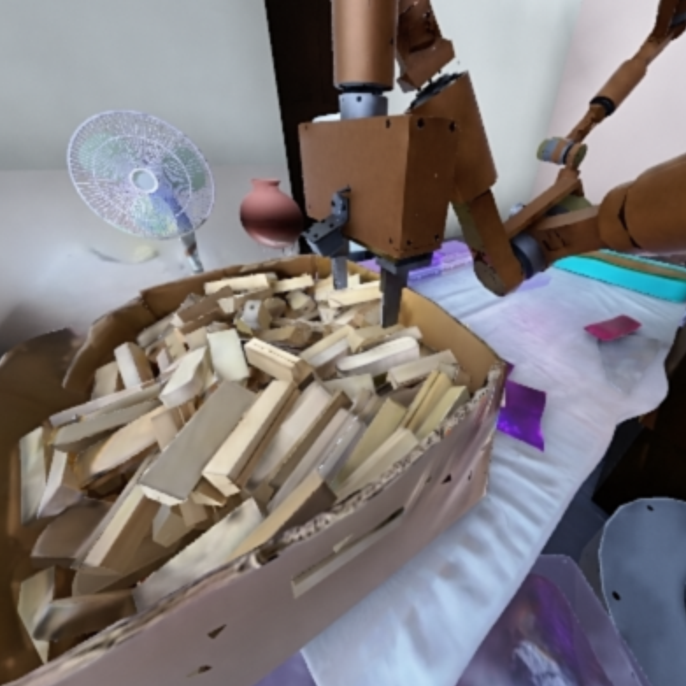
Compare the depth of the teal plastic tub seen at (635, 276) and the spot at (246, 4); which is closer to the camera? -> the teal plastic tub seen at (635, 276)
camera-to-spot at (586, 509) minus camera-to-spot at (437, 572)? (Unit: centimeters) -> roughly 64.5 cm
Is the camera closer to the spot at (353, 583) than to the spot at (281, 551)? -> no
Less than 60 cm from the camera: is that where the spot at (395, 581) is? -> yes
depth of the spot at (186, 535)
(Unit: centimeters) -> roughly 26.7 cm
